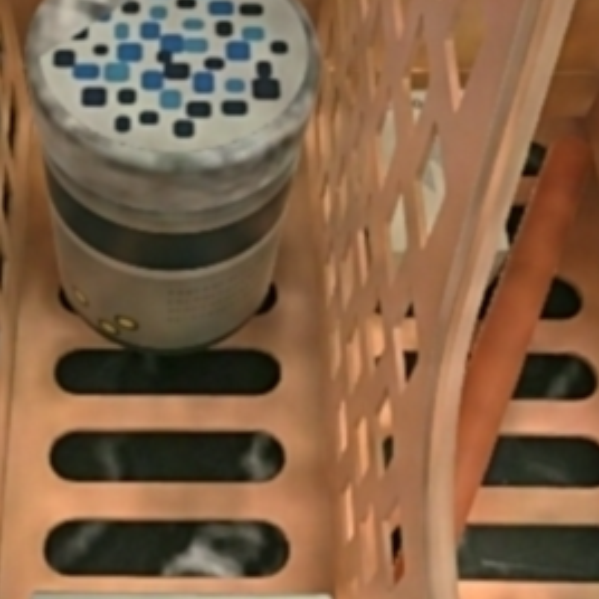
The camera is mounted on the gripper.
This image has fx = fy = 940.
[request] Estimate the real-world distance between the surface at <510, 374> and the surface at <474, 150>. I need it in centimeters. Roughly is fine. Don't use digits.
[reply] Twelve centimetres.
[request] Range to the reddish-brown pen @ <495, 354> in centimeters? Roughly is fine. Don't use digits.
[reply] Twenty-four centimetres.
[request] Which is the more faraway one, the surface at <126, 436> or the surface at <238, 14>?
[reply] The surface at <126, 436>.
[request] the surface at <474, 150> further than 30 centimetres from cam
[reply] No.
